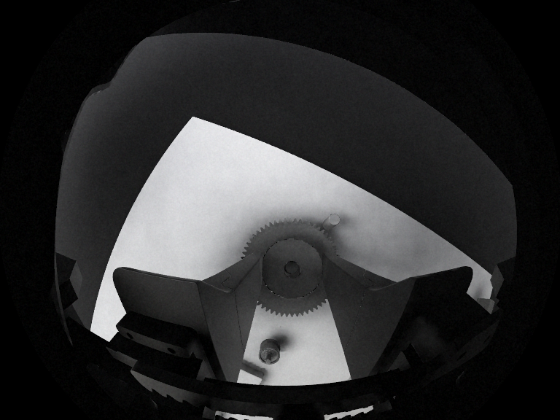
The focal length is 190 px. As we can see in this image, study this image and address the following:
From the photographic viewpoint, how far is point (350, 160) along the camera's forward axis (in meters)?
0.155

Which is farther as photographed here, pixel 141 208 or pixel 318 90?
pixel 318 90

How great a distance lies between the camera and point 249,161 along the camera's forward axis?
5.83 inches

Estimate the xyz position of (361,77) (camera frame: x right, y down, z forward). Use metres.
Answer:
(0.101, -0.164, 0.187)

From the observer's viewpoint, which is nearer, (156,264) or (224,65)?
(156,264)

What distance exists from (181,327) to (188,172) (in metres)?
0.134

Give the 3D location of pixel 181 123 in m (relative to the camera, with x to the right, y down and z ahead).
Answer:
(-0.100, -0.088, 0.167)

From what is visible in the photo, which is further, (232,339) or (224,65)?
(224,65)

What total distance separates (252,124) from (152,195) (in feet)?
0.360

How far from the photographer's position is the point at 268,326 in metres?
0.118

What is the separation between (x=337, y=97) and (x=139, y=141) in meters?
0.219

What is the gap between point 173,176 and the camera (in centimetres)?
14.6

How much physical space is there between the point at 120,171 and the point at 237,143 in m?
0.135

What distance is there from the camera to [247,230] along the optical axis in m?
0.135

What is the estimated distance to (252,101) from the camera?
172mm

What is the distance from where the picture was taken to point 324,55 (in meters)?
0.199

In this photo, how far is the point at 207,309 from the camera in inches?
1.55
